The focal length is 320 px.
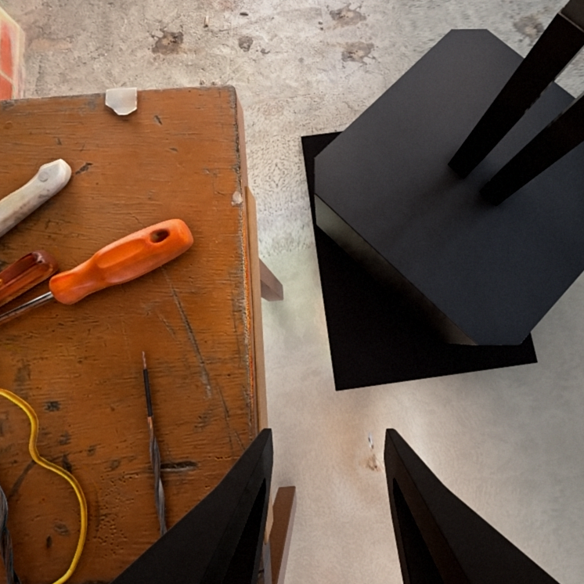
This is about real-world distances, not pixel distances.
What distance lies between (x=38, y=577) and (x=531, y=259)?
0.838 metres

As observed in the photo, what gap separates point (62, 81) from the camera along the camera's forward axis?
114.2cm

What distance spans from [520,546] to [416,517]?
109.0cm

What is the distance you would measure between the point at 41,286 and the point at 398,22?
1344mm

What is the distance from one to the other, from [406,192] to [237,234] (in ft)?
1.887

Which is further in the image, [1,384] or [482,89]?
[482,89]

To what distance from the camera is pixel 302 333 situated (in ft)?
3.048

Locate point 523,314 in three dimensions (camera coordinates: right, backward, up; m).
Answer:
(0.494, -0.630, -0.047)

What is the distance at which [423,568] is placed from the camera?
3.33 inches

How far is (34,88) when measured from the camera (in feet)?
3.768

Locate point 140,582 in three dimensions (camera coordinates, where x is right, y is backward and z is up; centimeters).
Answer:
(-2.4, -5.7, -4.8)

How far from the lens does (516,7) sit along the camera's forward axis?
100.7 cm

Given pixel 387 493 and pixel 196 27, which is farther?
pixel 196 27

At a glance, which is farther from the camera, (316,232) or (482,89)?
(316,232)

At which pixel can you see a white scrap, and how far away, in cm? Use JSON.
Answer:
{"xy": [127, 103], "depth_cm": 25.6}

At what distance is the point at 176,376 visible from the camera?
227 millimetres

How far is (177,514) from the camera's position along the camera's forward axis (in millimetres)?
215

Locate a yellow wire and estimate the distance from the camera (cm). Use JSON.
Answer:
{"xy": [82, 536], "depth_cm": 21.7}

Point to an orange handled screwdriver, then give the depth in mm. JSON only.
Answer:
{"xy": [142, 255], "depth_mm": 217}

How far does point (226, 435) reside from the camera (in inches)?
8.60
